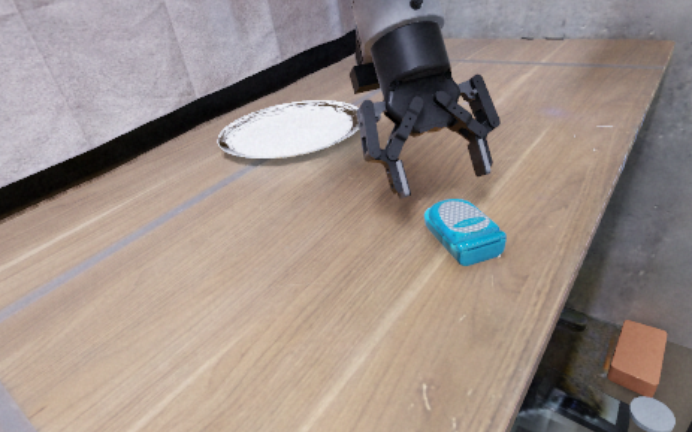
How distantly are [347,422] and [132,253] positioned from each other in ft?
1.132

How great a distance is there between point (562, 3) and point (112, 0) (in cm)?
99.1

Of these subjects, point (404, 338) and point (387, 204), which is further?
point (387, 204)

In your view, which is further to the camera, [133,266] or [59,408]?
[133,266]

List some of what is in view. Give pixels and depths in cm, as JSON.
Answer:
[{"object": "teal rounded box", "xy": [444, 221], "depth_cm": 43.4}, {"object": "orange case", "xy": [643, 343], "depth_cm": 126.5}, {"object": "white plate", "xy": [263, 136], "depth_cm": 76.9}]

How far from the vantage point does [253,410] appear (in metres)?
0.314

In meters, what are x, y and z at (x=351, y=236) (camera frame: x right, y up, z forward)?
(0.007, -0.023, 0.484)

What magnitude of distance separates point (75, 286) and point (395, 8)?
1.455 feet

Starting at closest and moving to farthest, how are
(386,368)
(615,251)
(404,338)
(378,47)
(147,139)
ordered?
1. (386,368)
2. (404,338)
3. (378,47)
4. (147,139)
5. (615,251)

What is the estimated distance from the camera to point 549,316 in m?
0.357

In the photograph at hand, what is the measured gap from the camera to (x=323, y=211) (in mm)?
536

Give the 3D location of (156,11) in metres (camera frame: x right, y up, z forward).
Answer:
(-0.314, 0.339, 0.709)

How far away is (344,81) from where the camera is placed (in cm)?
101.6

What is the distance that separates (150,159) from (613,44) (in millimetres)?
1033

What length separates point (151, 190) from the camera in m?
0.645

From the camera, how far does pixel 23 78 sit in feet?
1.900

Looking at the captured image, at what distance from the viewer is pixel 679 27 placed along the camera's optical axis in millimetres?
957

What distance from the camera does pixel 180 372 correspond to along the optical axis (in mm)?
350
